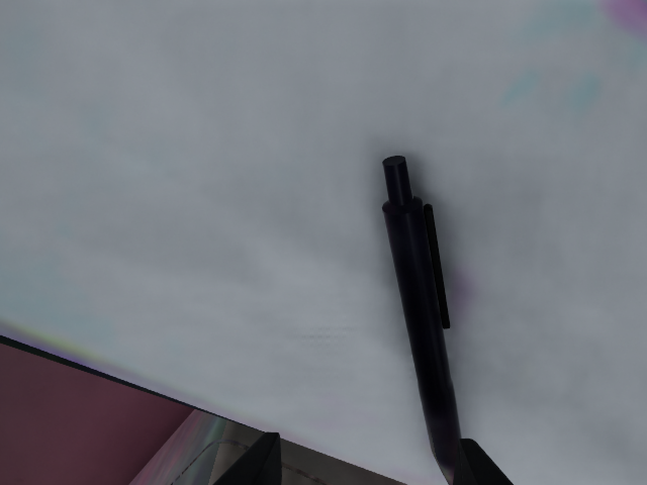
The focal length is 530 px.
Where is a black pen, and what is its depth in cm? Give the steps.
Location: (433, 368)
Edges: (405, 323), (448, 315)
Size in the image = √((448 − 405)² + (323 − 315)²) = 44 px
Real size ≈ 1.1 cm
Depth = focal length × real size / size in the image = 530 × 1.1 / 44 = 13.2 cm
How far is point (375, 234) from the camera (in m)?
0.132
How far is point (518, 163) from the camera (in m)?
0.122
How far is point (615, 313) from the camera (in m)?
0.146
